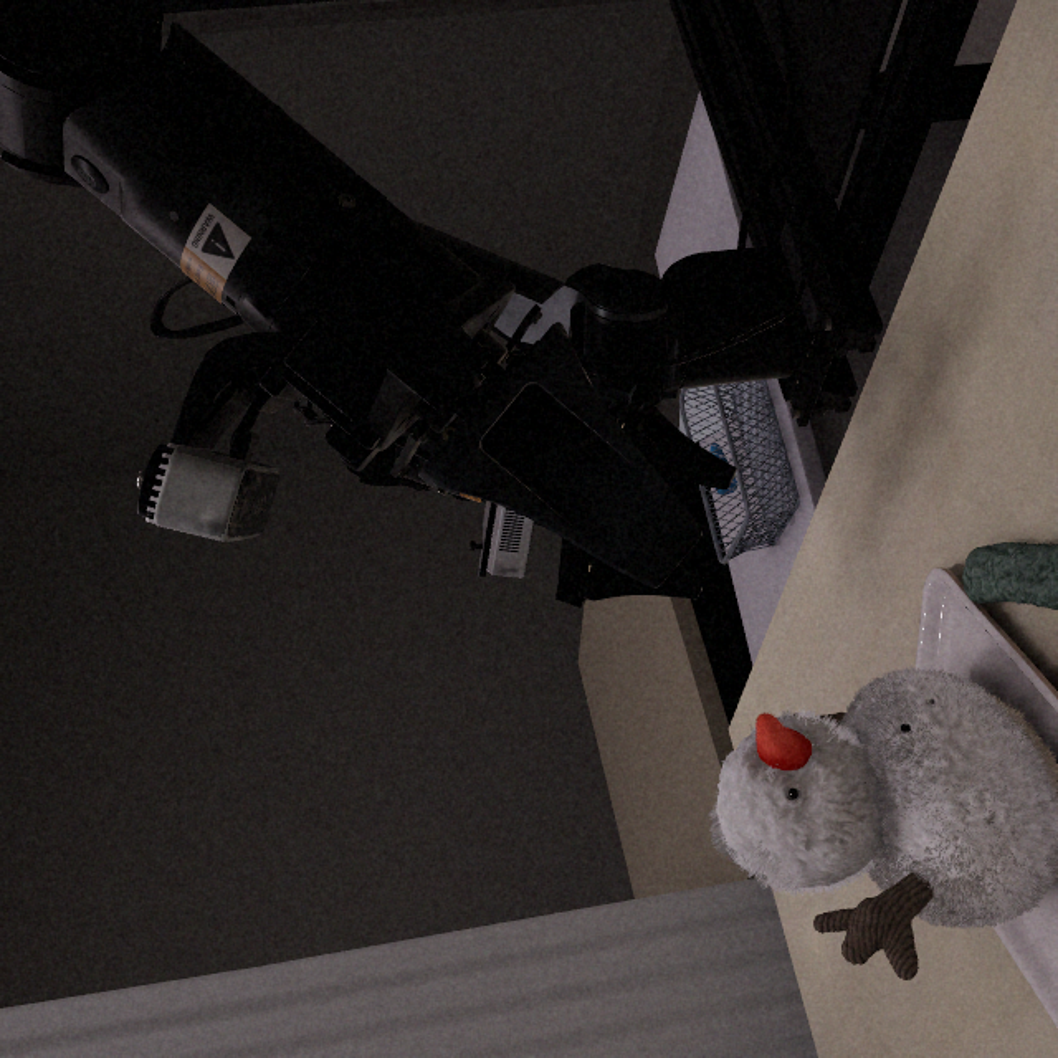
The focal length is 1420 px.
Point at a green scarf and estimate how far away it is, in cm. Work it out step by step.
Pixel: (1037, 582)
Edges: (1010, 542), (1010, 601)
Size in the image = 601 - 542 = 59 px
Real size ≈ 3.5 cm
Distance = focal length · real size / size in the image = 1420 · 3.5 / 59 = 84.2 cm
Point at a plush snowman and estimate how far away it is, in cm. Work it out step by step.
Pixel: (967, 825)
Edges: (782, 711), (1026, 912)
Size in the image = √((1026 - 782)² + (912 - 711)²) = 316 px
Real size ≈ 17.1 cm
Distance = focal length · real size / size in the image = 1420 · 17.1 / 316 = 76.8 cm
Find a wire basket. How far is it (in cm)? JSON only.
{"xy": [738, 546], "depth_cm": 137.2}
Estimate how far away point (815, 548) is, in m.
1.179
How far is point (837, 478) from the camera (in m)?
1.109
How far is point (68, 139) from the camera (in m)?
0.414
